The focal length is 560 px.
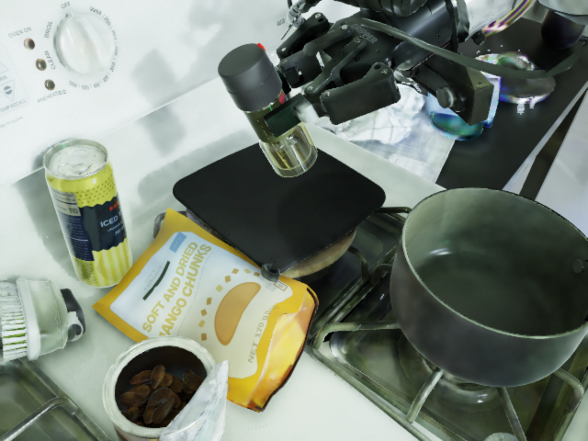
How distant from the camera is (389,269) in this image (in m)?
0.554

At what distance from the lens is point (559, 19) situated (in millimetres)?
1332

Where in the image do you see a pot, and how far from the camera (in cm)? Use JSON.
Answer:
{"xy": [487, 277], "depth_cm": 54.7}

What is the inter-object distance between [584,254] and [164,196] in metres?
0.447

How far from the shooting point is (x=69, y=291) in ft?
1.808

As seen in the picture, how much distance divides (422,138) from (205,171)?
566 millimetres

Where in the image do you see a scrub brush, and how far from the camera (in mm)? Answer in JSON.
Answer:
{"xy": [25, 302], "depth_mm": 502}

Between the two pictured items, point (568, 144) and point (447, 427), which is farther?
point (568, 144)

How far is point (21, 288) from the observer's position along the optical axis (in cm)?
52.4

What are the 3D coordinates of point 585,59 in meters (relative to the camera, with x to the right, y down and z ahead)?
(0.702, -0.388, 1.352)

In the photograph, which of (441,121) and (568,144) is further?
(568,144)

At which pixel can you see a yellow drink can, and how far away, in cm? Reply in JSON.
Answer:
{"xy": [78, 160], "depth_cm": 48.1}

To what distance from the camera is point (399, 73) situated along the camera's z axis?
120.4cm

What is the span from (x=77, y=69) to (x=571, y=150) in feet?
5.621

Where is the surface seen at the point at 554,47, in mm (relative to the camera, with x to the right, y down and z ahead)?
(643, -427, 1386)

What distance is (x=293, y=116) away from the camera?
461 mm

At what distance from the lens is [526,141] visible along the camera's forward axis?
3.562ft

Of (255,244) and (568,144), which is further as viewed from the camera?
(568,144)

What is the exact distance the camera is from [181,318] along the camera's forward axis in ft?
1.673

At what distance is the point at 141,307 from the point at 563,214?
1.723 meters
